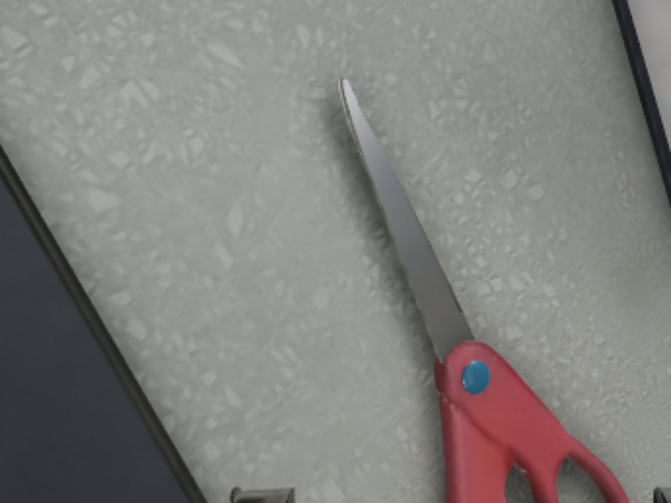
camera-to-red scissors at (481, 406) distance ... 293 millimeters
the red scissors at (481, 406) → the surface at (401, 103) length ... 90 millimeters
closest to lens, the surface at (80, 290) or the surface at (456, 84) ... the surface at (80, 290)
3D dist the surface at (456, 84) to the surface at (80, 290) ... 126 millimeters
